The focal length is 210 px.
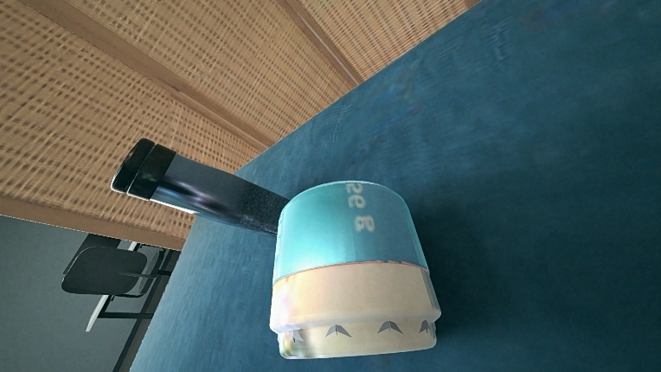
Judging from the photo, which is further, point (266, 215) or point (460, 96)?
point (266, 215)

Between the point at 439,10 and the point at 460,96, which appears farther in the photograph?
the point at 439,10

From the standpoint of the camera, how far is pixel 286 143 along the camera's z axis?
302 mm

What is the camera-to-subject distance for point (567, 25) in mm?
104

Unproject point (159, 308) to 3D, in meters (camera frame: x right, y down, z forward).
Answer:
(-0.345, 0.247, 0.422)

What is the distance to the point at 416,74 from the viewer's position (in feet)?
0.547

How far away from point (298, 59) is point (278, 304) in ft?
3.067

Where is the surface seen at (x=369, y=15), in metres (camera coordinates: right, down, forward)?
(0.135, -0.603, 0.740)

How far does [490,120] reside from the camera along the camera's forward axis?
0.111 meters

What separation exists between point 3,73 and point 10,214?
0.967ft

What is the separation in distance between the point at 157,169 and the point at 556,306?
20.1 cm

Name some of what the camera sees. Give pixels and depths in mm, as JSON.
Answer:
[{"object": "dark bottle", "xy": [209, 198], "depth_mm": 150}]

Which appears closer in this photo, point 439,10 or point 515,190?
point 515,190

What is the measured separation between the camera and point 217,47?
681 millimetres

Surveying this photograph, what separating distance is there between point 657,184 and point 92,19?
945 mm

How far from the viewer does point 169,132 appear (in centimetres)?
61.0

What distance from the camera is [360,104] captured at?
8.14 inches

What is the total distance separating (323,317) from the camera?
58 millimetres
